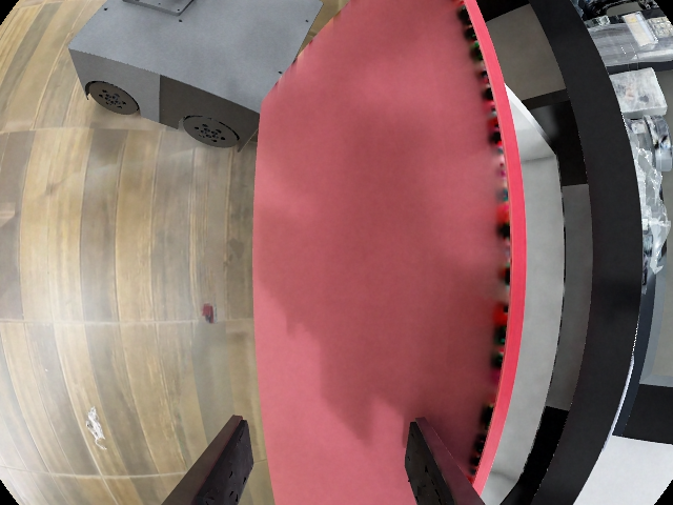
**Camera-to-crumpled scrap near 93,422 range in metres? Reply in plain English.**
Depth: 0.540 m.

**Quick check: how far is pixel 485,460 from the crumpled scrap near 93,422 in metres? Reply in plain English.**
~1.079 m

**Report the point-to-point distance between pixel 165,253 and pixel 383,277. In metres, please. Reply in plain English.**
Roughly 0.824 m.

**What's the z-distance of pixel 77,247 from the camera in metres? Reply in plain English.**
About 0.575 m from the camera.

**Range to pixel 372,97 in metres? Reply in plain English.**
The depth is 0.117 m.

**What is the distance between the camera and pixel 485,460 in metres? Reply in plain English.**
Depth: 0.070 m.

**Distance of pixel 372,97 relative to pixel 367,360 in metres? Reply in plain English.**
0.122 m

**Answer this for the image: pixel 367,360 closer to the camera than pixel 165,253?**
yes

